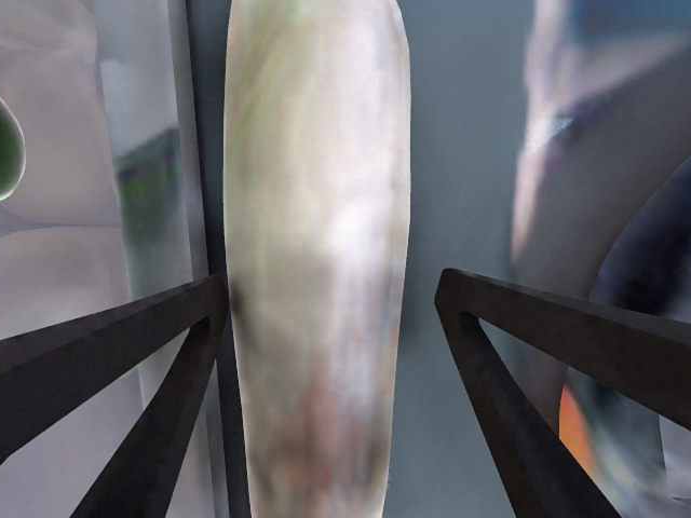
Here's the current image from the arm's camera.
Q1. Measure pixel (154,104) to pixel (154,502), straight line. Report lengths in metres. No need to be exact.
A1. The straight-line distance between pixel (154,104) and pixel (154,502) is 0.12 metres.

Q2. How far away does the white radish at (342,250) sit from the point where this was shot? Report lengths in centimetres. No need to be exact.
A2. From the lens, the white radish at (342,250) is about 6 centimetres away.

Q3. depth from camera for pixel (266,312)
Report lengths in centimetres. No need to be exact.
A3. Pixel (266,312) is at a depth of 7 centimetres.

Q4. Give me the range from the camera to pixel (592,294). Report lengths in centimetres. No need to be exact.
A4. From the viewpoint of this photo, pixel (592,294) is 11 centimetres away.

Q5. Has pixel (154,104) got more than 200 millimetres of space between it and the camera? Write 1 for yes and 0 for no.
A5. 0

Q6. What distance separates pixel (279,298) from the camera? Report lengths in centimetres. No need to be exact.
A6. From the lens, pixel (279,298) is about 7 centimetres away.

